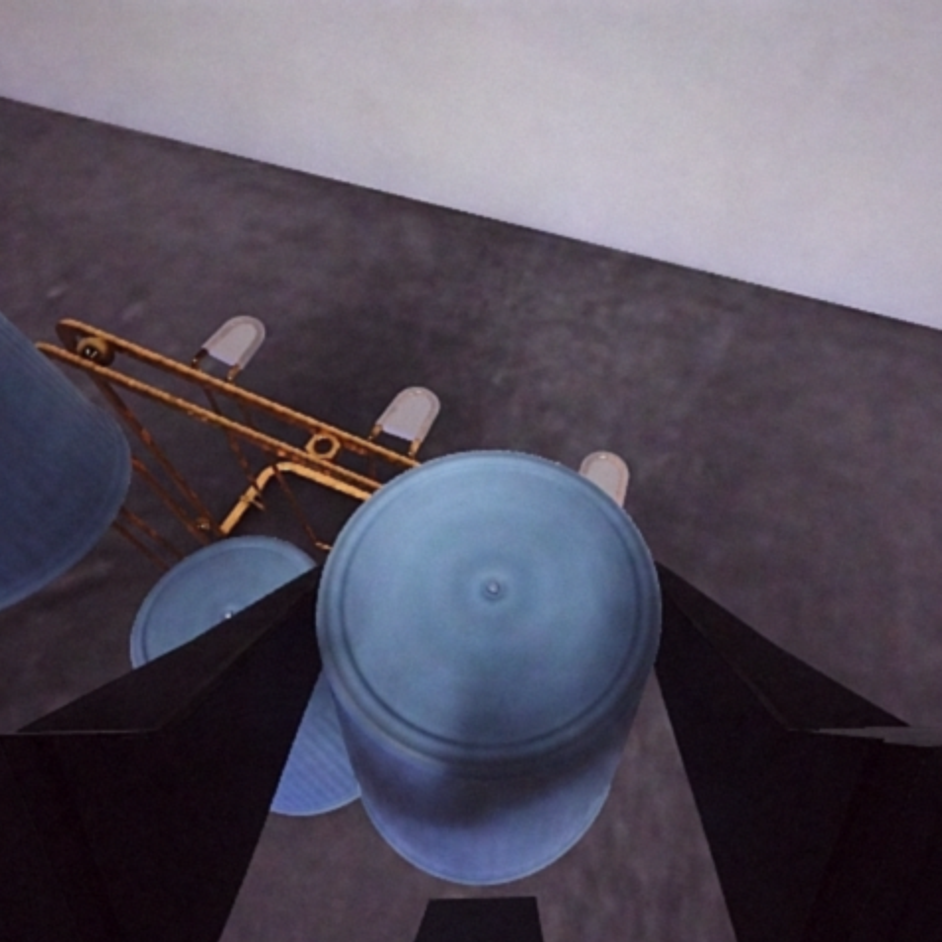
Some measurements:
How far to go forward till I'm level with the gold wire cup holder at (411,415)?
Answer: Looks like 0.117 meters.
In the end effector's frame, what is the left/right and up/down move toward the gold wire cup holder at (411,415)?
Answer: About 0.035 meters to the left and 0.002 meters up.
What's the distance from the claw tips to point (538,182)?
Answer: Around 0.437 meters to point (538,182).
Would the gripper have to move left or right to meet point (662,840)?
Answer: Right, judging by the image.
Lateral offset, tool tip to point (852,627)?
Answer: 0.202 meters to the right, approximately.
Along the approach direction, how far is point (852,627) past the fingertips?
Answer: 0.169 meters in the pointing direction.
In the end effector frame, what up/down move lines me up with point (852,627)?
Answer: Moving 0.149 meters down aligns it.
